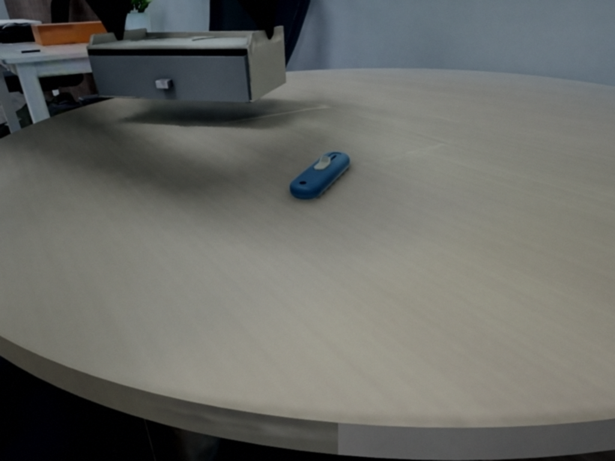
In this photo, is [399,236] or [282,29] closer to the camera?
[399,236]

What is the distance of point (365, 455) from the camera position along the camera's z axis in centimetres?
19.8

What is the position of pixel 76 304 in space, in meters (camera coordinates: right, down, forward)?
(-0.142, 0.045, 0.269)

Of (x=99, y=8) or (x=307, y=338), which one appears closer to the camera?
(x=307, y=338)

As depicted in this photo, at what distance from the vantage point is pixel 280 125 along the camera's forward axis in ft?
2.044

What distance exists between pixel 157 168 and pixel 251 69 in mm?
188

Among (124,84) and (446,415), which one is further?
(124,84)

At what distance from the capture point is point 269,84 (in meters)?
0.634

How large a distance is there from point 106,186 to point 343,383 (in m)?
0.341

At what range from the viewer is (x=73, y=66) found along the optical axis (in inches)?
58.86

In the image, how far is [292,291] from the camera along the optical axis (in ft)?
0.894

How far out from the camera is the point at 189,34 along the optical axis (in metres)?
0.703

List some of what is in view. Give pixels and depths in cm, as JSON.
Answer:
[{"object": "blue utility knife", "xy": [336, 162], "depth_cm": 43.7}, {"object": "drawer box", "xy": [184, 54], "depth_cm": 71.6}]

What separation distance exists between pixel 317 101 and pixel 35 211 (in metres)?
0.495

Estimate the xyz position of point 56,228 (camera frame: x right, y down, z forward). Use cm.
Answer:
(-20.7, -0.1, 36.1)

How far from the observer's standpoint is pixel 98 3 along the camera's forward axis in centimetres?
62.6

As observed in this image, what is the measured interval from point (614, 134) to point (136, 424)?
849mm

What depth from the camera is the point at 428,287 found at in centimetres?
27.1
